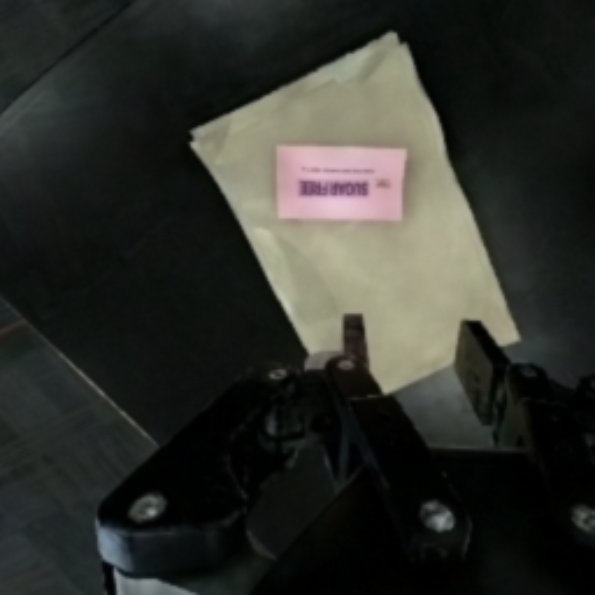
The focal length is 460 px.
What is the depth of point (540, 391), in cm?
12.0
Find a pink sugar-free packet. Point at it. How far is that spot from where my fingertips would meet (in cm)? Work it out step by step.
Where the fingertips would meet: at (409, 340), depth ~ 17.6 cm
Pink sugar-free packet: at (361, 170), depth ~ 22.2 cm
Ahead = object depth - fingertip depth = 22.2 - 17.6 = 4.6 cm
Right of the fingertips ~ -1.8 cm
Down from the fingertips ~ -7.6 cm
Total distance = sqrt(ahead**2 + right**2 + down**2) = sqrt(4.6**2 + (-1.8)**2 + (-7.6)**2) = 9.1 cm
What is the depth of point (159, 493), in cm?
7.9
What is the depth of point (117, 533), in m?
0.07
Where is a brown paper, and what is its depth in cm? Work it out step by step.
Location: (433, 266)
Edge pixels: (305, 93), (423, 376)
Span in pixels = sqrt((423 - 305)**2 + (376 - 93)**2) = 307 px
Actual span ~ 16.3 cm
Distance from the camera = focal length * actual span / span in pixels = 460 * 16.3 / 307 = 24.4 cm
